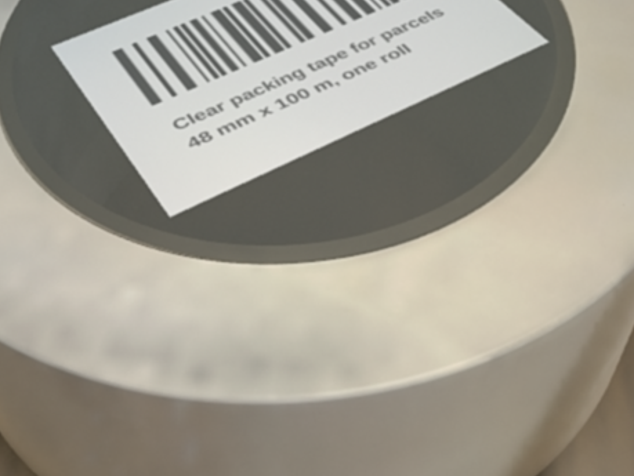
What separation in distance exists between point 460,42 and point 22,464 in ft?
0.30

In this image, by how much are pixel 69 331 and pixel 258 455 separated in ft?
0.09

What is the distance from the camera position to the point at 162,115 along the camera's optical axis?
0.431 ft

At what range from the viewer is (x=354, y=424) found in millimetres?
110

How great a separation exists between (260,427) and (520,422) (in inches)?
1.45

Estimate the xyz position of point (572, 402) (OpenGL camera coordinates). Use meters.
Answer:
(0.035, -0.023, -0.136)

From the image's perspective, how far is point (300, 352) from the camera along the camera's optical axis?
0.355 ft

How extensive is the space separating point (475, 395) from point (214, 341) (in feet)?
0.10

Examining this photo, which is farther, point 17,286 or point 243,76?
point 243,76

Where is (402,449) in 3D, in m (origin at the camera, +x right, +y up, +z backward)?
(0.010, -0.025, -0.118)

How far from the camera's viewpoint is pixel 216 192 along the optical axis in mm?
123

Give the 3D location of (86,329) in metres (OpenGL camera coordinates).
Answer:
(-0.026, -0.010, -0.111)

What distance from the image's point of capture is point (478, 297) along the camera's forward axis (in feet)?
0.37

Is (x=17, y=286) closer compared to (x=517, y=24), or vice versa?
(x=17, y=286)

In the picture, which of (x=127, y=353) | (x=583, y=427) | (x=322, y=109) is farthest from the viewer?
(x=583, y=427)

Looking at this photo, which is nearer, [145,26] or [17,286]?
[17,286]

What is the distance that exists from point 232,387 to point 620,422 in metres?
0.08

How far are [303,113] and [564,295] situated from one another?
0.138 ft

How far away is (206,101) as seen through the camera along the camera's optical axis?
0.13m

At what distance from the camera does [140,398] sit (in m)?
0.11

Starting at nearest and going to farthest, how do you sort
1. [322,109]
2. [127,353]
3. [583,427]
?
[127,353], [322,109], [583,427]

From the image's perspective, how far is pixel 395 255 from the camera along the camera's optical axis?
11.7 cm

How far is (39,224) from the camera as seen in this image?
0.395 feet
